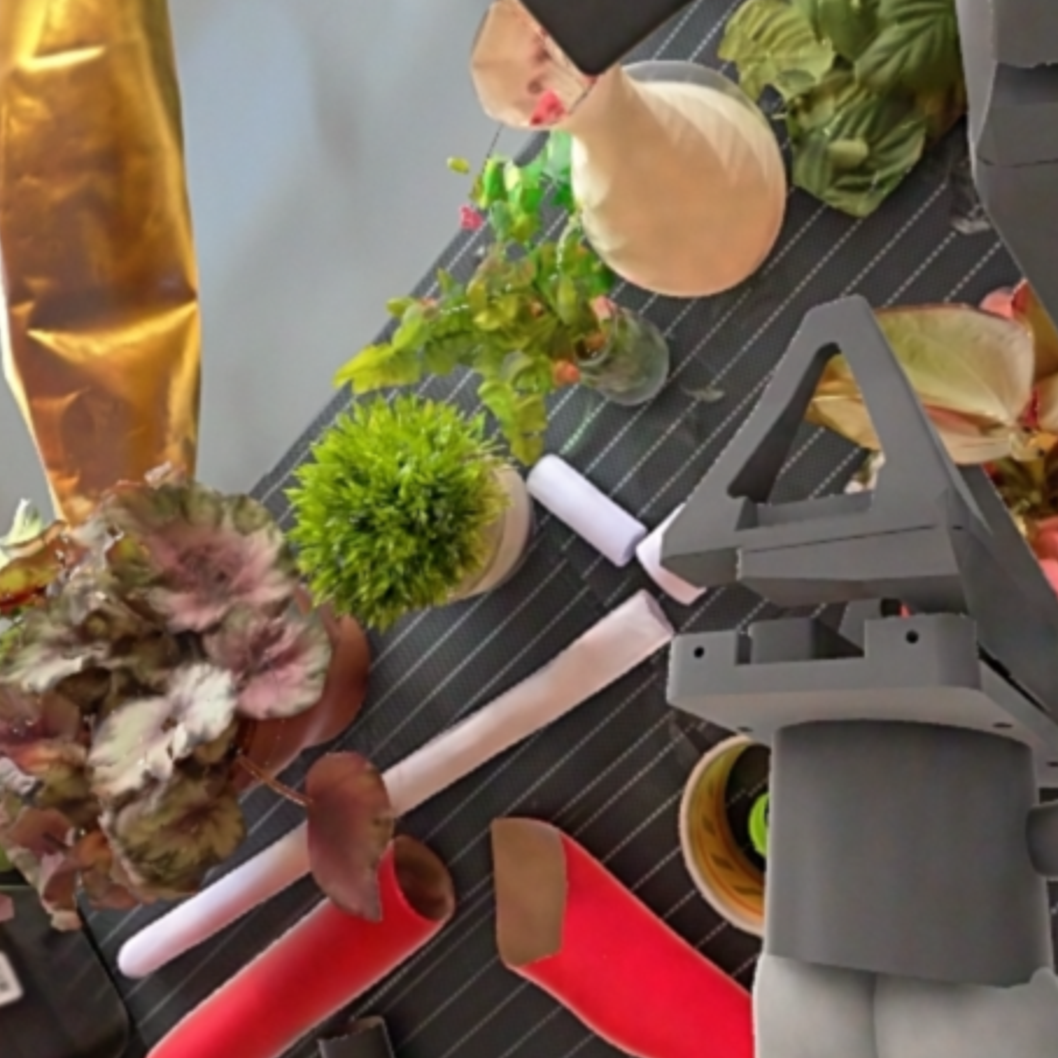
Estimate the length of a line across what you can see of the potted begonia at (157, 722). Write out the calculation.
Actual size: about 19.5 cm
Edges: (132, 482), (176, 899)
Size in pixels = sqrt((176 - 132)^2 + (899 - 482)^2) = 419 px
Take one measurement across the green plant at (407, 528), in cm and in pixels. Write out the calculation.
Actual size: about 11.6 cm
Edges: (355, 401), (440, 607)
Size in pixels = sqrt((440 - 355)^2 + (607 - 401)^2) = 223 px
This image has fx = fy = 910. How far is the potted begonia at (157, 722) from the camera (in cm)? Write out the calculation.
Distance = focal length * actual size / size in pixels = 910 * 19.5 / 419 = 42.4 cm
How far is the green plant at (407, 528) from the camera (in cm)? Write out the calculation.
Distance = focal length * actual size / size in pixels = 910 * 11.6 / 223 = 47.3 cm
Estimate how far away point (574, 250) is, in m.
0.426
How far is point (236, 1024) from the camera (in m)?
0.515
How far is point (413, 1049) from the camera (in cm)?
51.8
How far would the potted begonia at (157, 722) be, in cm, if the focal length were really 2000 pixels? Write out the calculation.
Distance = focal length * actual size / size in pixels = 2000 * 19.5 / 419 = 93.1 cm
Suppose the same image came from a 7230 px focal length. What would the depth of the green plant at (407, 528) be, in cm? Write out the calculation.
Distance = focal length * actual size / size in pixels = 7230 * 11.6 / 223 = 376.1 cm
